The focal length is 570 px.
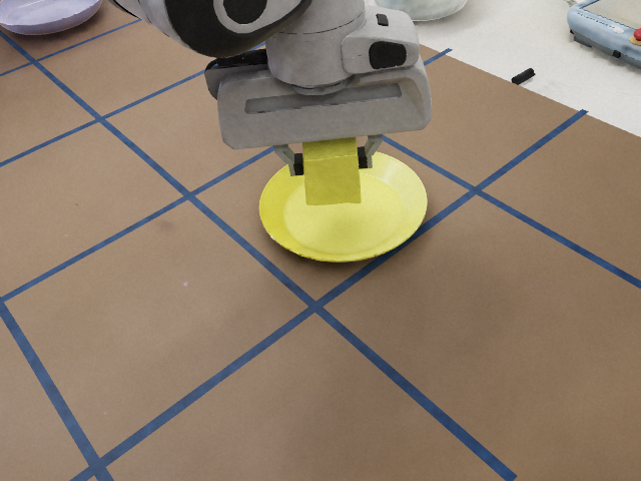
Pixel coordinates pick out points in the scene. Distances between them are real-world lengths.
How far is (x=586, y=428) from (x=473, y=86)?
517 mm

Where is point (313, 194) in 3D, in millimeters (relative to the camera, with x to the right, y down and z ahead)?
(-7, -46, 581)

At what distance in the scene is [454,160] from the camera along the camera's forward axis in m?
0.704

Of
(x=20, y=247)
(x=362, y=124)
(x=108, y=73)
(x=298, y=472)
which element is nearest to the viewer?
(x=298, y=472)

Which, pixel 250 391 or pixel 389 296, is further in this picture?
pixel 389 296

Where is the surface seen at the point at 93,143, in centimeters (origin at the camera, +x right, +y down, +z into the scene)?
(-31.3, -13.3, 78.8)

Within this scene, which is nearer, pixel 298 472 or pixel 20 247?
pixel 298 472

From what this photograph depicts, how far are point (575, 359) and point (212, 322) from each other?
33.4 centimetres

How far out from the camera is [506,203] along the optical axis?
644 millimetres

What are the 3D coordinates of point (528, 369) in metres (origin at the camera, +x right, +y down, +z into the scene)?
(0.181, 0.112, 0.497)

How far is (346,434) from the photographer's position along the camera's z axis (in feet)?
1.536

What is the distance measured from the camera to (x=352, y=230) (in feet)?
2.055

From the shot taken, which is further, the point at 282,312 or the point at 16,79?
the point at 16,79

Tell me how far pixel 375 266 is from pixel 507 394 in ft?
0.598

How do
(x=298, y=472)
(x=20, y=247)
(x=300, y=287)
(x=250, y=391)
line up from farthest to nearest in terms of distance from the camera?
(x=20, y=247)
(x=300, y=287)
(x=250, y=391)
(x=298, y=472)

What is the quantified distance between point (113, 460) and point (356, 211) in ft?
1.142

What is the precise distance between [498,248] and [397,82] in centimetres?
21.0

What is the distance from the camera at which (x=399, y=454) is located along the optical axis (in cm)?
45.3

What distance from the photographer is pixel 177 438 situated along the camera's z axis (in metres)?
0.476

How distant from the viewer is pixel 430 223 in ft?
2.068

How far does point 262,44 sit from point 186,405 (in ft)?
2.155

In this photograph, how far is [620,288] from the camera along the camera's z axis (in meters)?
0.551

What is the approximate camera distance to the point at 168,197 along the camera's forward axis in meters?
0.695
